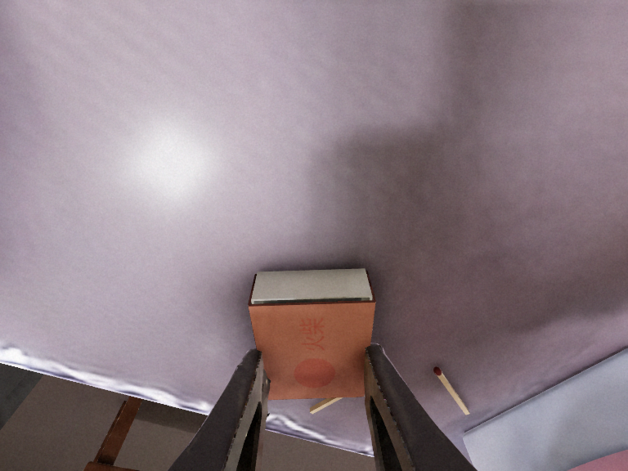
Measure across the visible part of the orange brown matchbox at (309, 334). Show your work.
Actual span ≈ 3.5 cm
Edges: (254, 336), (371, 332)
Apparent span = √((371 − 254)² + (336 − 332)²) = 117 px
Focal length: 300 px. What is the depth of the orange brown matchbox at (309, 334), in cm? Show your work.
Depth = focal length × actual span ÷ apparent span = 300 × 3.5 ÷ 117 = 9.0 cm
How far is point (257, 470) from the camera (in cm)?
8.0
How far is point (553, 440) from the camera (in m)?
0.122
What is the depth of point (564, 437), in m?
0.120
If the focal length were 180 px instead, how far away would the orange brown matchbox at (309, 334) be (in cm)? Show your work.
Depth = focal length × actual span ÷ apparent span = 180 × 3.5 ÷ 117 = 5.4 cm
